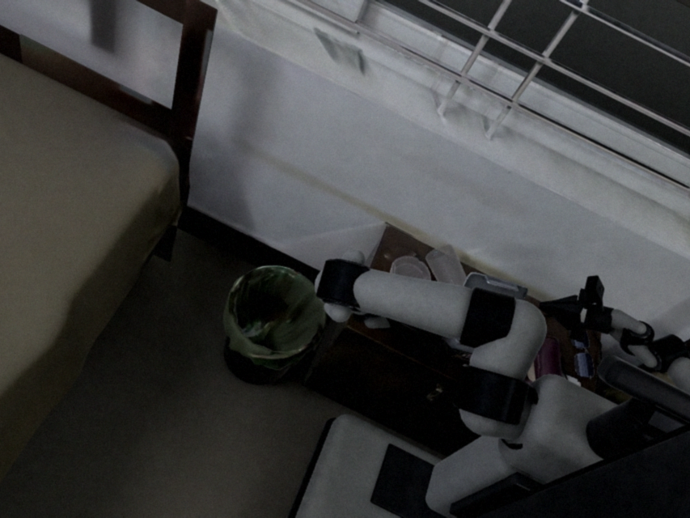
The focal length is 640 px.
What's the distance to the blue tinted glasses at (583, 365) from the camera position in feet? -> 5.0
Distance of the lined trash bin at (278, 326) from the lens in feet? -> 5.7
What's the camera depth reading for the point at (433, 443) in feet? -> 5.7
What is the distance between the camera and the point at (260, 245) in feet? -> 6.0
Find the distance between the point at (220, 237) and the camera. Answer in feet. -> 6.1
